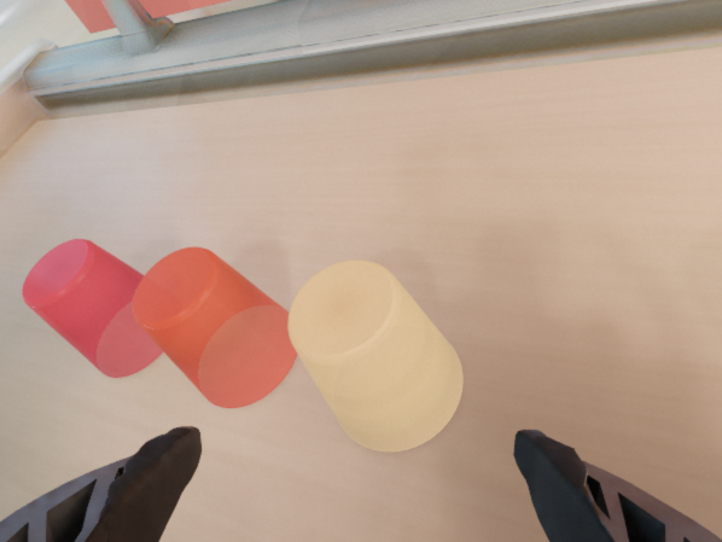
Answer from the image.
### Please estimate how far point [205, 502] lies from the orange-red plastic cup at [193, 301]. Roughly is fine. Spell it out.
Twelve centimetres

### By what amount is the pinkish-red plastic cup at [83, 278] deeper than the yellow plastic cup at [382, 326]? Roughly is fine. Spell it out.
Eleven centimetres

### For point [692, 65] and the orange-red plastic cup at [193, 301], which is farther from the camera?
Point [692, 65]

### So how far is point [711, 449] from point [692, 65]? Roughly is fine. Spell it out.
Twenty-seven centimetres

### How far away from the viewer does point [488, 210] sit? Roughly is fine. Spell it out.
Thirty-five centimetres

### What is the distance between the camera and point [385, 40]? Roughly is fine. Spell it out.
Forty-nine centimetres

